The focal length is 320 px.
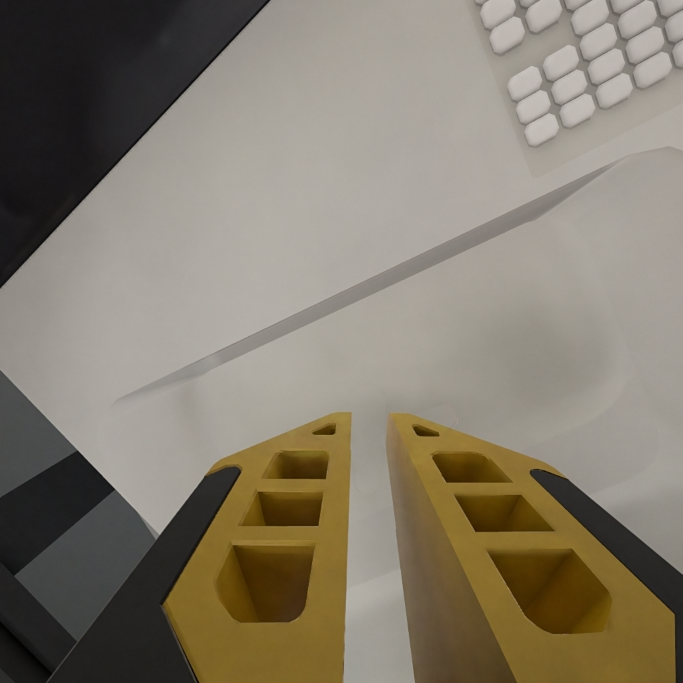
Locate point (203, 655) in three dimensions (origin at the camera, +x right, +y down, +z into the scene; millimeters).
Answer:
(-13, 28, 29)

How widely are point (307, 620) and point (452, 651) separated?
24 millimetres

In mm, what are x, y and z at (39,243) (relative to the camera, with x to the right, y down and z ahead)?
(-119, -38, 126)

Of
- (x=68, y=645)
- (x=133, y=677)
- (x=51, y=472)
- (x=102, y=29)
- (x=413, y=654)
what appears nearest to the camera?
(x=133, y=677)

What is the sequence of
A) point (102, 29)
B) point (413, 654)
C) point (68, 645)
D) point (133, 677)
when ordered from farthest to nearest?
1. point (68, 645)
2. point (102, 29)
3. point (413, 654)
4. point (133, 677)

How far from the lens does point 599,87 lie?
0.101m

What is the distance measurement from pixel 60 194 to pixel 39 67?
0.042m

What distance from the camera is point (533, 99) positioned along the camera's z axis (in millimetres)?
102

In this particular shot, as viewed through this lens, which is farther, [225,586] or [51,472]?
[51,472]

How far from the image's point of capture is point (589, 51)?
0.323 feet

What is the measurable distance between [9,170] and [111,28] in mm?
64

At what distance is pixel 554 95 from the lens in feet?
0.336

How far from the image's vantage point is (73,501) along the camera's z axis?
227mm

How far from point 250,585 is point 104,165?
0.144 meters

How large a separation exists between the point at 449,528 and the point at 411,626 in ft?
0.128

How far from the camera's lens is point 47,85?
0.114 meters

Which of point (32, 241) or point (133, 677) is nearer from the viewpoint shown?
point (133, 677)

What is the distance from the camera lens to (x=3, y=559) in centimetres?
18.2

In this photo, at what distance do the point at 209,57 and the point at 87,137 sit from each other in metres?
0.053

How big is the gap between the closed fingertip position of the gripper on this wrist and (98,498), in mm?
262

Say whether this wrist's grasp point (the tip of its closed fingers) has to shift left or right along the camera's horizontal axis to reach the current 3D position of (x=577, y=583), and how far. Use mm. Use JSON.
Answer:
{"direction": "right", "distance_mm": 22}

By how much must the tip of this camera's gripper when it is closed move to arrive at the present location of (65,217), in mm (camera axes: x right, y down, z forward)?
(-114, -71, 36)

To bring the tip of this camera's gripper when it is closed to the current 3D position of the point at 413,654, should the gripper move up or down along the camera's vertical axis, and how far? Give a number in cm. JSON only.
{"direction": "down", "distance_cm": 3.9}

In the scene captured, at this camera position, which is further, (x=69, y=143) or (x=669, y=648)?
(x=69, y=143)

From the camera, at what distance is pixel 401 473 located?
0.235 ft

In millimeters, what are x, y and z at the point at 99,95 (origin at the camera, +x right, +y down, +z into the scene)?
(-86, -87, 113)

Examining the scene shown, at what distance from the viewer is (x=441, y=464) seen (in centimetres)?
6.6
